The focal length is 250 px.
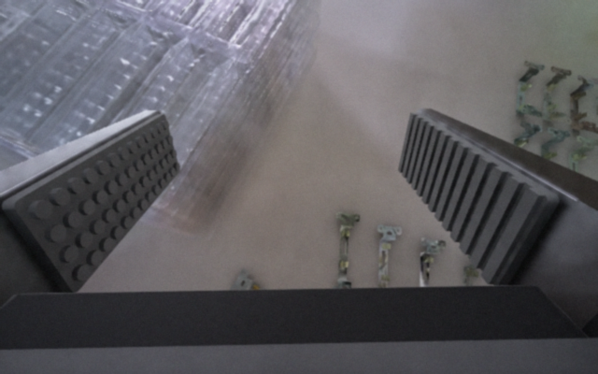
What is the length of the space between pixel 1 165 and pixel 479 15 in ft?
2.742

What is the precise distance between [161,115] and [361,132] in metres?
0.351

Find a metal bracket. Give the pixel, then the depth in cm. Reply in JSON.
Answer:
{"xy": [383, 274], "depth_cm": 33.4}

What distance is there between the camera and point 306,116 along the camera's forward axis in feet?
1.332

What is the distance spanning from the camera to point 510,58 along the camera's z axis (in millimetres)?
442

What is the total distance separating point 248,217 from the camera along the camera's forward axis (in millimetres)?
358

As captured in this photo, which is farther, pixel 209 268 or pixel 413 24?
pixel 413 24

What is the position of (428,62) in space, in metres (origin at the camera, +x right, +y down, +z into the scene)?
(0.224, -0.216, 0.439)

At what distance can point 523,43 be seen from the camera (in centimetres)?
45.2

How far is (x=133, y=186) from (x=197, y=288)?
307mm

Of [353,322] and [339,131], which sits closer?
[353,322]

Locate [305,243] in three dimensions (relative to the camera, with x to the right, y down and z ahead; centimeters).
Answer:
(0.8, 7.7, 34.7)

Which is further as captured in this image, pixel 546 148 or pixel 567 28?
pixel 567 28

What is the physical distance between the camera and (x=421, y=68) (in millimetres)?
434

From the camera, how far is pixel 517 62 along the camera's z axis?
17.31 inches

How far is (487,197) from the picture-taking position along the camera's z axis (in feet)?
0.170

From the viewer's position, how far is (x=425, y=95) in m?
0.418
